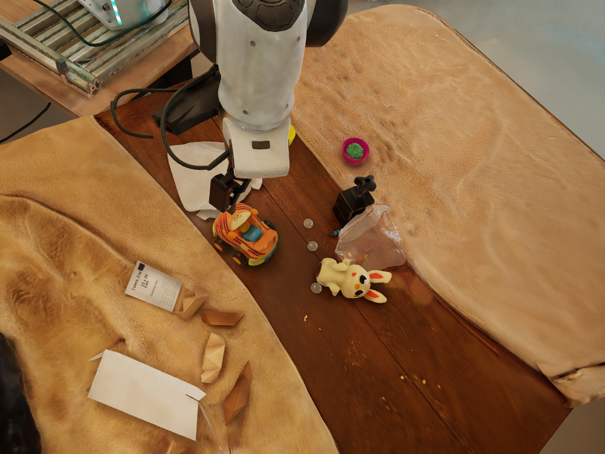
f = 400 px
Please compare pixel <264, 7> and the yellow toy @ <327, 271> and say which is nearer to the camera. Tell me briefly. Pixel <264, 7> is nearer the lens.
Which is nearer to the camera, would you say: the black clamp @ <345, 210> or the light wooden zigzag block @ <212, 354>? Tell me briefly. The light wooden zigzag block, I think.
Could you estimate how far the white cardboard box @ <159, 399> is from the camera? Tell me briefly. Around 55.0cm.
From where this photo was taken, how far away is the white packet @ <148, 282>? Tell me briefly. Roughly 66.7cm from the viewpoint.
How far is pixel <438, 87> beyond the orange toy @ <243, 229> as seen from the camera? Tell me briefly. Pixel <438, 87> is 31.2cm farther back.
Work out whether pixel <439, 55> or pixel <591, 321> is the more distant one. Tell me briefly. The more distant is pixel <439, 55>.
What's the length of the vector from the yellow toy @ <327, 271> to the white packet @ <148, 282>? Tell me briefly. About 30.7cm, straight-line.
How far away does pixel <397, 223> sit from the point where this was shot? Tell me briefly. Estimated at 81.6cm.
